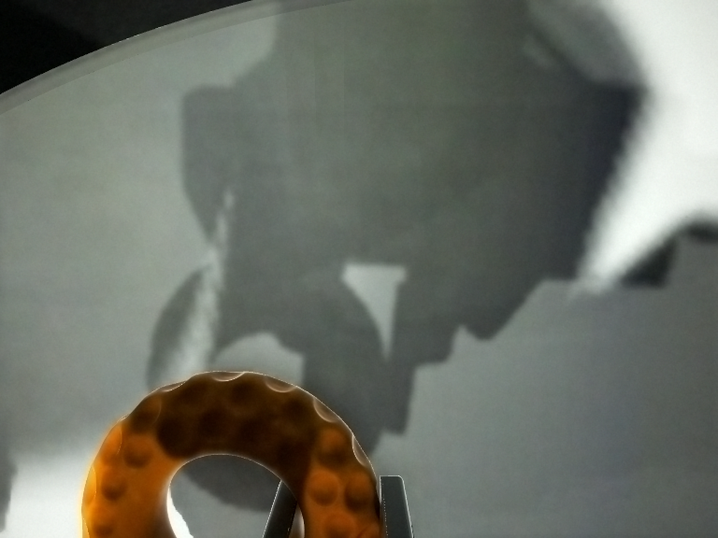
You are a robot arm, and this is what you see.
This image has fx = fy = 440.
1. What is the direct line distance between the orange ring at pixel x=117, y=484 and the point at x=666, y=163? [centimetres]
19.6 cm.
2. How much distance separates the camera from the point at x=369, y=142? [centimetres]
15.6 cm.
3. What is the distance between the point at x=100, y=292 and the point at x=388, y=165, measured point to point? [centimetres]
11.7 cm.
